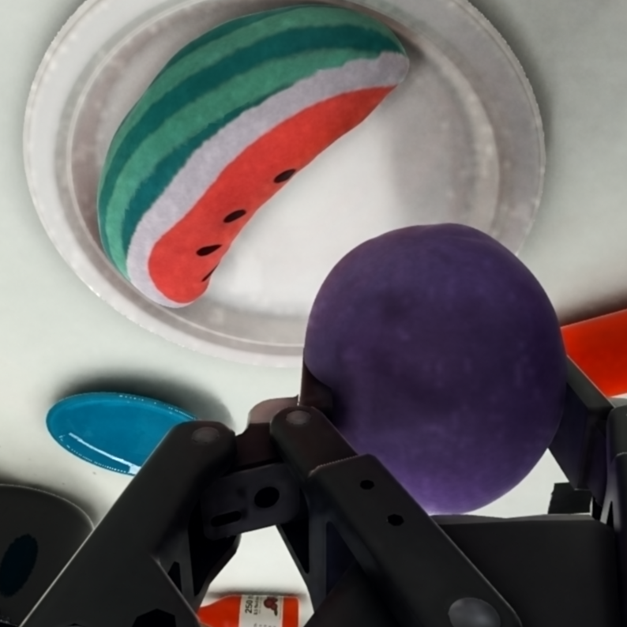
### Camera distance of the stuffed watermelon slice located at (x=222, y=111)? Use meters.
0.160 meters

### Farther one, point (x=346, y=134) or point (x=257, y=140)?
point (x=346, y=134)

### Answer this for the image: point (x=201, y=311) closer to the camera than point (x=490, y=242)?
no

### Which sits closer to the camera, point (x=302, y=6) or point (x=250, y=230), in this frame?
point (x=302, y=6)

